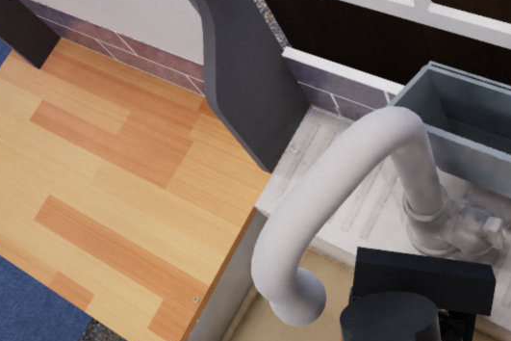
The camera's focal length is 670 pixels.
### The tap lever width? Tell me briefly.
Close to 38 mm.

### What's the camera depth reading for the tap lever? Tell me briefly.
497 mm.

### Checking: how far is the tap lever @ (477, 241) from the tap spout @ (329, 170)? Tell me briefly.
Looks like 202 mm.

